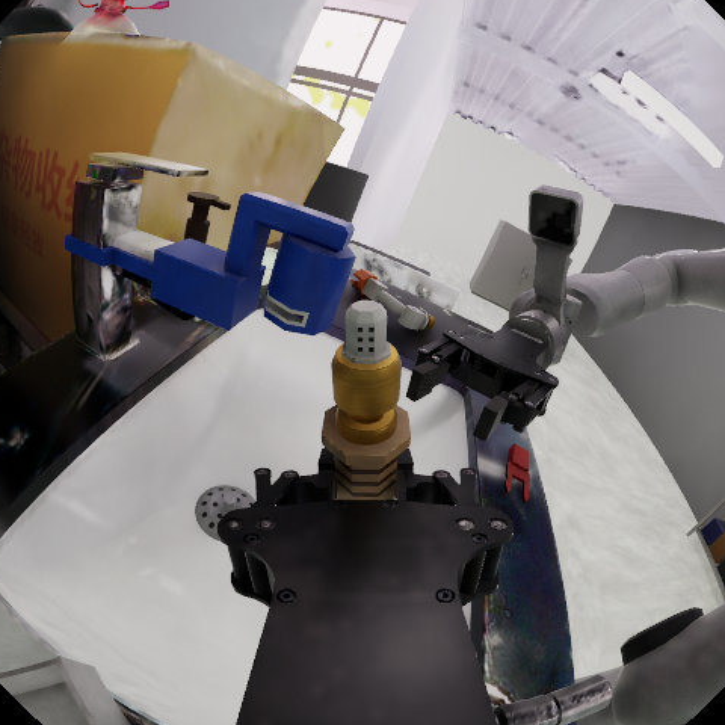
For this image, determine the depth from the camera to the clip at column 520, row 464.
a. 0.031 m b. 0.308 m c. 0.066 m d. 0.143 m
b

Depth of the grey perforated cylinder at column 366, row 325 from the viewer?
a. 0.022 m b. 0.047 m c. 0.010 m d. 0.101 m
d

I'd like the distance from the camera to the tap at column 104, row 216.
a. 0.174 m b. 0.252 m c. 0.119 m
a

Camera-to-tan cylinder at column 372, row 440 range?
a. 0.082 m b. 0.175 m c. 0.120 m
c

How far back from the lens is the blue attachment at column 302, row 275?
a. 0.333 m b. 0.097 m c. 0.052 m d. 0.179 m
d

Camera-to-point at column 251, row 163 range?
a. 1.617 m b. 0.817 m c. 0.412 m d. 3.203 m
c

